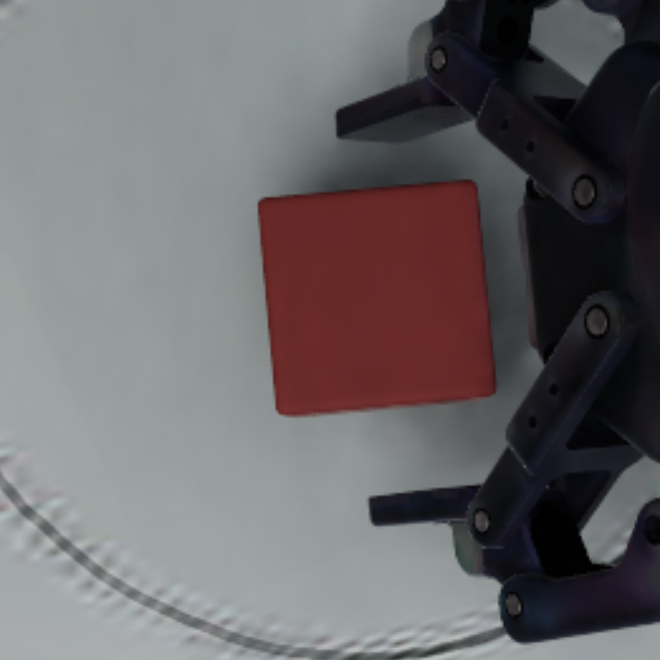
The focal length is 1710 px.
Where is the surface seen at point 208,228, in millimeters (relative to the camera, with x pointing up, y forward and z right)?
(26, 442, -31)

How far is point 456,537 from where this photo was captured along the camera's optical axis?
37.7 cm

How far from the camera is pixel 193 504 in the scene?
1.437ft

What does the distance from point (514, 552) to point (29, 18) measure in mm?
192

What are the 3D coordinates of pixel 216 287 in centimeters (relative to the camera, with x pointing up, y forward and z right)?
(1.1, 44.1, -2.9)

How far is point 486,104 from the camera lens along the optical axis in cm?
35.3

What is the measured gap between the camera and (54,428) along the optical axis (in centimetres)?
44.0

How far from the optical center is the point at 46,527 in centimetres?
43.9

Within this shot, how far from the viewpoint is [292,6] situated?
0.445 meters

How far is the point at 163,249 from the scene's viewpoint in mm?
442

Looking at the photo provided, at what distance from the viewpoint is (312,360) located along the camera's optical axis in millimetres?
388

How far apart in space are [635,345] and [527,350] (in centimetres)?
10.8

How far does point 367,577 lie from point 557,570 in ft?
0.283
